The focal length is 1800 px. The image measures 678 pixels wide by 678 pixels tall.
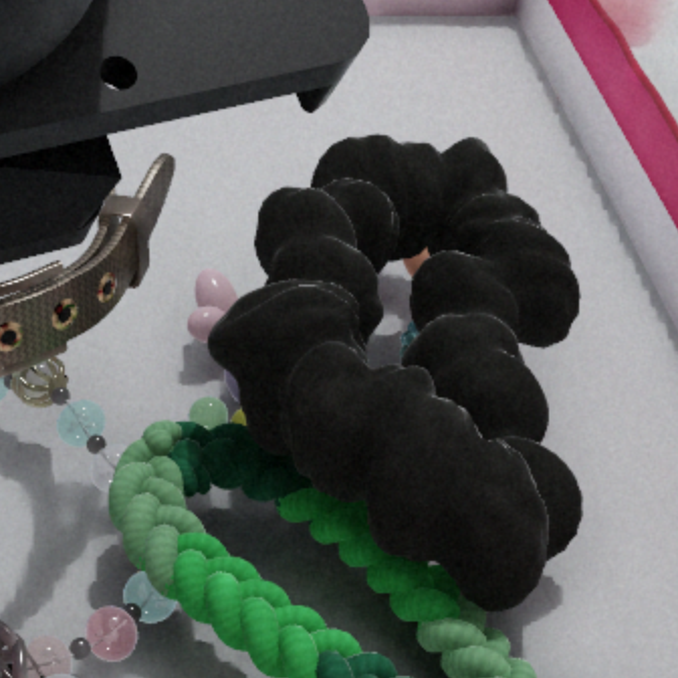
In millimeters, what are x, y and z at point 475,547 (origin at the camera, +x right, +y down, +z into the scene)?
(20, 30, 266)

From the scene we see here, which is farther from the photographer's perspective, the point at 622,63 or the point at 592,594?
the point at 622,63

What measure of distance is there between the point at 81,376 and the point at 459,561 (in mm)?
92

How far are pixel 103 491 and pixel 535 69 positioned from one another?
0.609ft

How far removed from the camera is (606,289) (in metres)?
0.36

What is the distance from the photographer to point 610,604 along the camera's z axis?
289 mm

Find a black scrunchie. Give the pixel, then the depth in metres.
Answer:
(293, 335), 0.273 metres

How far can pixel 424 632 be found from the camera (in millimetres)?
271

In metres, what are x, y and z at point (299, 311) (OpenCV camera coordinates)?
(-0.006, -0.004, 0.275)

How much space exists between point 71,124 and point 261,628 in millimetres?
97

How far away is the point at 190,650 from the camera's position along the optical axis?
0.28m

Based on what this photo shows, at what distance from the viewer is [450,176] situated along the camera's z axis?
322 mm

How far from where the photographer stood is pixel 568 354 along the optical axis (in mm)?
343

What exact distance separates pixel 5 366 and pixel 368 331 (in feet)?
0.21

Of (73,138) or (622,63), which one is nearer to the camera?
(73,138)

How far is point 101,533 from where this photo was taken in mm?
295

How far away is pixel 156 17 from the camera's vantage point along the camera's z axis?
190 millimetres
